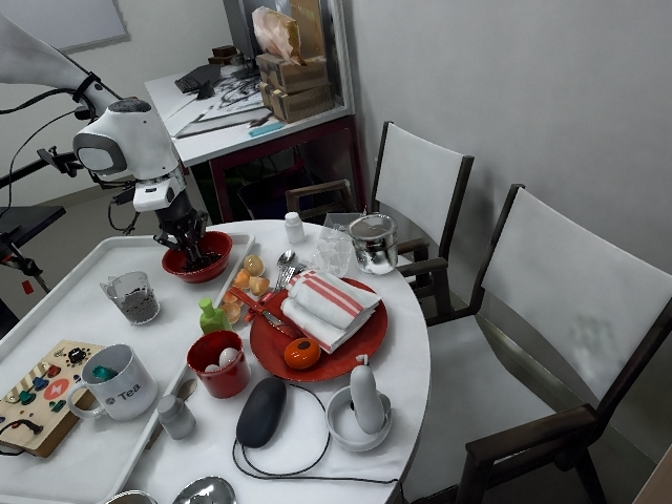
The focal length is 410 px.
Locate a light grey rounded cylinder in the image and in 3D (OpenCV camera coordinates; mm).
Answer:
(372,410), at (49, 214, 553)

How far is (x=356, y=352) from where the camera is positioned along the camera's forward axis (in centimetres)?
70.1

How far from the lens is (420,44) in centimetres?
131.2

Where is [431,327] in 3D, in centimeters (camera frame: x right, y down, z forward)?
(27.5, 21.7, 118.2)

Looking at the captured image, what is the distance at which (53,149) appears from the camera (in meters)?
1.186

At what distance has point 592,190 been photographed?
95.9 cm

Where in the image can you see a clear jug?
[117, 293]

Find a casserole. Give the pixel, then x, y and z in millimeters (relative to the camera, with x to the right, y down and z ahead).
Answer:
(385, 239), at (101, -24, 828)

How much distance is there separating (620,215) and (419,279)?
553mm

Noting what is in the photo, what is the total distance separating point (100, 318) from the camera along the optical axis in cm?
89.1

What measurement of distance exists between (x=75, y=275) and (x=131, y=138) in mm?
475

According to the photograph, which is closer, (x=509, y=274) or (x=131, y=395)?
(x=131, y=395)

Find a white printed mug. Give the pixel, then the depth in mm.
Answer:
(130, 397), 653 mm

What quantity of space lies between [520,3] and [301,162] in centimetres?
146.1

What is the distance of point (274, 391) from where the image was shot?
635mm

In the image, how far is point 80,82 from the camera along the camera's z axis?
0.797 meters

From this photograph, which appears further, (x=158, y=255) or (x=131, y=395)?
(x=158, y=255)

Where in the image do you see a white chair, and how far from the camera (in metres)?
(568, 299), 0.904 metres

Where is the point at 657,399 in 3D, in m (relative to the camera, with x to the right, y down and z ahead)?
(0.801, 0.367, 1.016)

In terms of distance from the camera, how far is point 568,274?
89.3 centimetres

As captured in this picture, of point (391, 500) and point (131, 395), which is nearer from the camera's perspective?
point (391, 500)

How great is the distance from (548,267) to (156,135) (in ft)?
2.882
